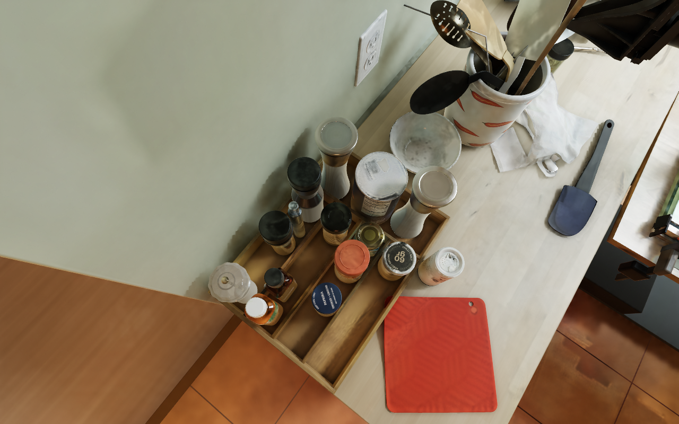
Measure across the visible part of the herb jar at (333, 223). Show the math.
Real size ≈ 4.7 cm
Edge pixels: (321, 223), (351, 223)
Size in pixels = 351 - 321 = 30 px
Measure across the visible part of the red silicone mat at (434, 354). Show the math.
Real size ≈ 19.0 cm
Edge pixels: (384, 354), (491, 354)
Size in pixels = 491 - 384 = 107 px
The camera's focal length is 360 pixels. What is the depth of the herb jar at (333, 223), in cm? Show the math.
Depth = focal length × real size / size in pixels = 360 × 4.7 / 30 = 56.4 cm
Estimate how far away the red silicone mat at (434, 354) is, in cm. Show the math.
Depth = focal length × real size / size in pixels = 360 × 19.0 / 107 = 63.9 cm
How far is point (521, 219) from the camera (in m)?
0.708
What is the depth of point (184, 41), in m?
0.264
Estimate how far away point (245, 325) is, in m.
1.498
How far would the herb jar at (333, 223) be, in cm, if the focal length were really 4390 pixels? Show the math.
Depth = focal length × real size / size in pixels = 4390 × 4.7 / 30 = 687.8 cm
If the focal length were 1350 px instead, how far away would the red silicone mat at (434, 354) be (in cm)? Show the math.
Depth = focal length × real size / size in pixels = 1350 × 19.0 / 107 = 239.7 cm
